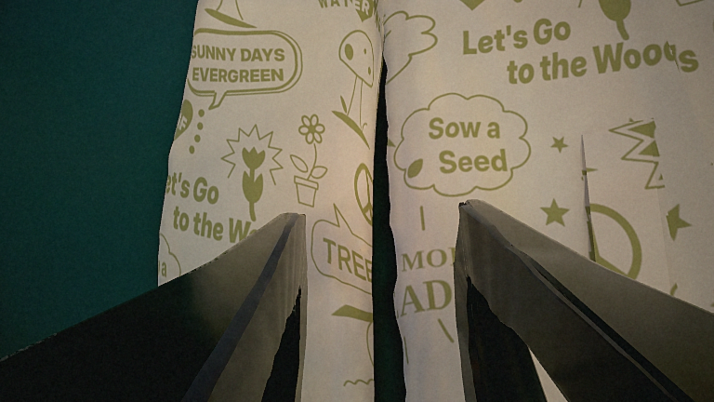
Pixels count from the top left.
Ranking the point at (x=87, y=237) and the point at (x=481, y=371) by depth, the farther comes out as the point at (x=87, y=237).
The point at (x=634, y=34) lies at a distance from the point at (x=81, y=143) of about 26.0 cm.
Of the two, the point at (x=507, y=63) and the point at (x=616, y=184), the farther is the point at (x=507, y=63).
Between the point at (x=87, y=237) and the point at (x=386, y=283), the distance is 15.1 cm.
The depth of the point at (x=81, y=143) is 28.1 cm.
